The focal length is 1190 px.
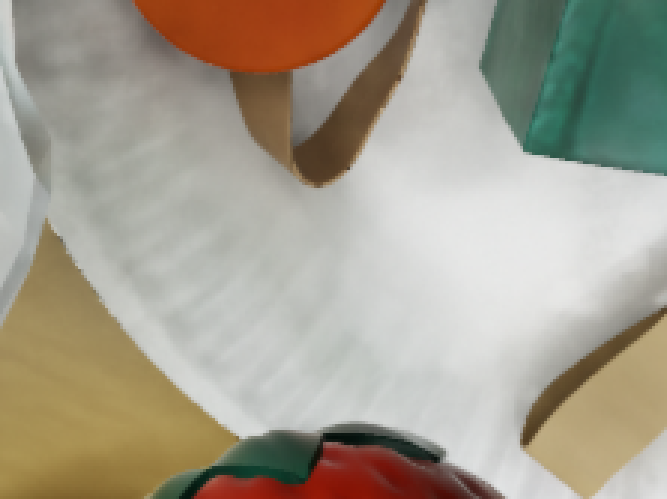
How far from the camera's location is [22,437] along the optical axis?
21.2 cm

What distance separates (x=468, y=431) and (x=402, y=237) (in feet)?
0.112

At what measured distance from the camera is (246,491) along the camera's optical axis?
0.087 m

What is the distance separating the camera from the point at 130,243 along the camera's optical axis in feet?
0.573

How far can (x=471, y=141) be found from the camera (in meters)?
0.188

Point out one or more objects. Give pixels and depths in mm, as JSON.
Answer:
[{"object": "green block", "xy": [665, 16], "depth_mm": 145}]

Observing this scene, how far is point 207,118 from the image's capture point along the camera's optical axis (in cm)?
17.5

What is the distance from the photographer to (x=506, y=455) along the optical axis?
0.201 m

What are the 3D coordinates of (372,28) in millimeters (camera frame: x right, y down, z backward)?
(5, -32, -179)

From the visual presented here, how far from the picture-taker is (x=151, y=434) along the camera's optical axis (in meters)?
0.213

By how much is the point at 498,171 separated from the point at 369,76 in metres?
0.028

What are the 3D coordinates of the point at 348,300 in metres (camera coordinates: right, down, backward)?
(0.002, 0.008, -0.191)

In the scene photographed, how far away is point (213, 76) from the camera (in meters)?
0.173
